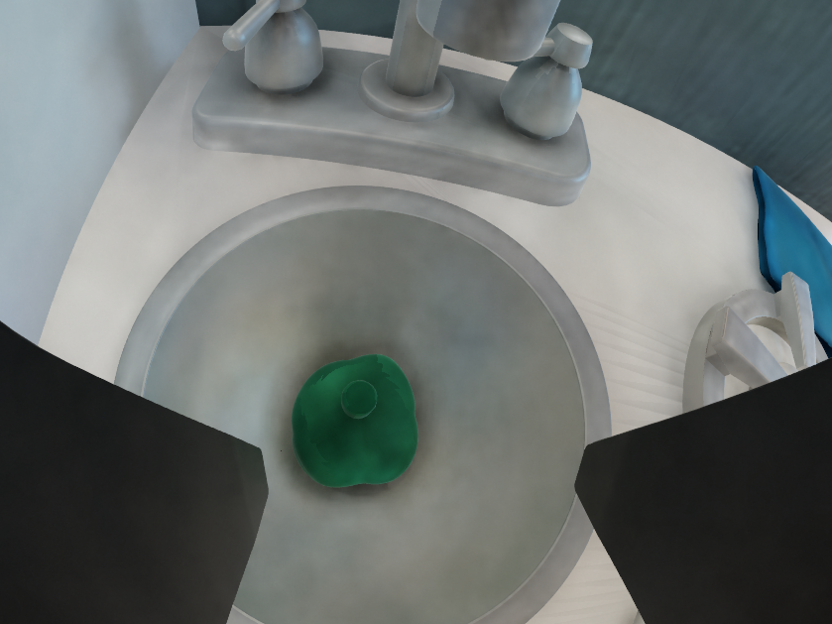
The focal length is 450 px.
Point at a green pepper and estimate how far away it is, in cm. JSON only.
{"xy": [344, 403], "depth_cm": 15.0}
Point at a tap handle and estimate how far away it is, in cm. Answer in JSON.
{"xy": [546, 78], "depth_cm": 12.7}
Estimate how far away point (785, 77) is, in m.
0.14
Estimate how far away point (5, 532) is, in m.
0.02
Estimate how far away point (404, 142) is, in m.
0.15
